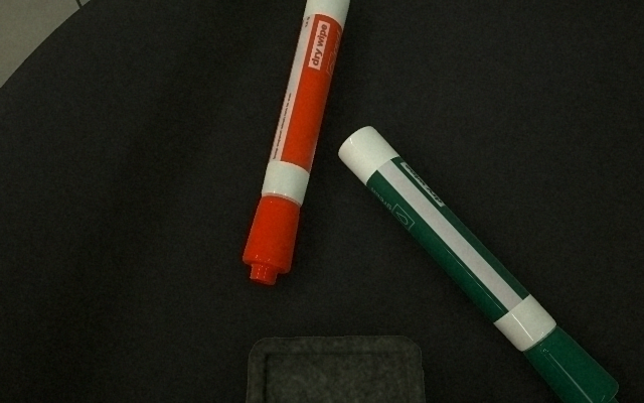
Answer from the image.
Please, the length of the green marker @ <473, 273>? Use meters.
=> 0.092
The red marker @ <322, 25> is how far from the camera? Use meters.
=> 0.218
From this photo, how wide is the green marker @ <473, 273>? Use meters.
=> 0.015
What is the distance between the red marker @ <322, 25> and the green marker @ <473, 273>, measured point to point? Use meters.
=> 0.109
